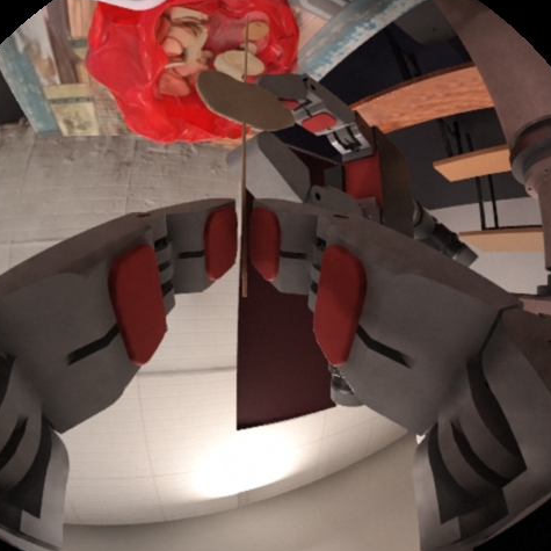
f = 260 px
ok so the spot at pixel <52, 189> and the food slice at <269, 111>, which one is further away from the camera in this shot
the spot at pixel <52, 189>
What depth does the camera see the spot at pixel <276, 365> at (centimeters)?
around 166.2 cm
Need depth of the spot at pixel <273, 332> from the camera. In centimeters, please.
around 165.4 cm
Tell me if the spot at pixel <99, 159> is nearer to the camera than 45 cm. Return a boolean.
false
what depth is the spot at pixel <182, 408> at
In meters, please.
around 1.319 m
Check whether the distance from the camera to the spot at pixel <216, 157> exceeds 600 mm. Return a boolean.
true
